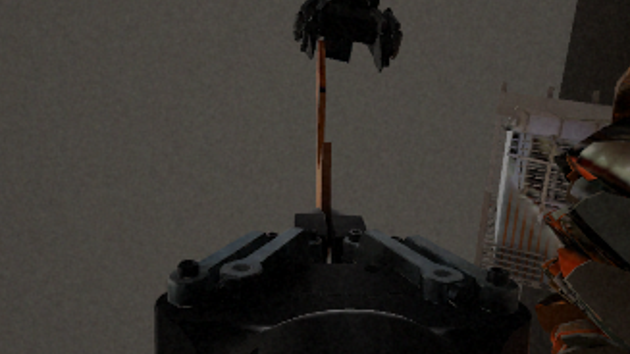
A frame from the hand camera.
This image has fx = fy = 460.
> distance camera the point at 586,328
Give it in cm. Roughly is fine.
Approximately 57 cm.
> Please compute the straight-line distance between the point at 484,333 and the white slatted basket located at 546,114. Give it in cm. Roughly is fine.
Approximately 72 cm.
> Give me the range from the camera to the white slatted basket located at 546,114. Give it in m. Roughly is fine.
Approximately 0.74 m.
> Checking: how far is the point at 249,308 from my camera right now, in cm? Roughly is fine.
Approximately 12 cm.
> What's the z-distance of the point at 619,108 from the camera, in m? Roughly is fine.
Approximately 0.70 m.
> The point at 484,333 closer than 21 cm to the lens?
Yes.
